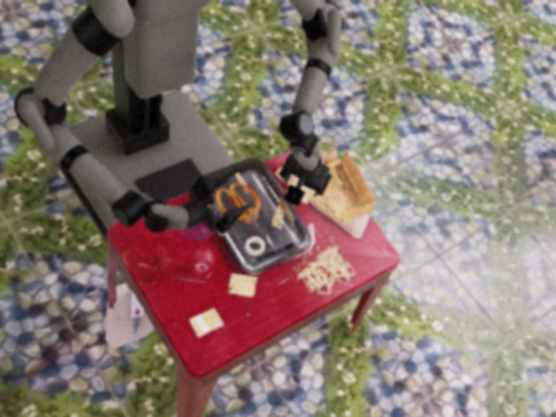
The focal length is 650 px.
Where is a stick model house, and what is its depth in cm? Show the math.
Position in the image: (350, 213)
Opposite edges: (325, 215), (360, 171)
Span in the image = sqrt((360 - 325)^2 + (215 - 171)^2) = 56 px
Physical span ≈ 15.7 cm
Depth = focal length * physical span / span in the image = 650 * 15.7 / 56 = 182.2 cm
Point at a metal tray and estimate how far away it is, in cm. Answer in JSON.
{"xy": [270, 195], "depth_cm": 176.4}
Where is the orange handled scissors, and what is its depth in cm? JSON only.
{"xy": [253, 221], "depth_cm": 170.3}
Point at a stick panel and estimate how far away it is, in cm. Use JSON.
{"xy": [202, 321], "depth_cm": 155.7}
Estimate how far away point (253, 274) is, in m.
1.632
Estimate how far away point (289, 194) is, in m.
1.625
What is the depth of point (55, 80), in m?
1.369
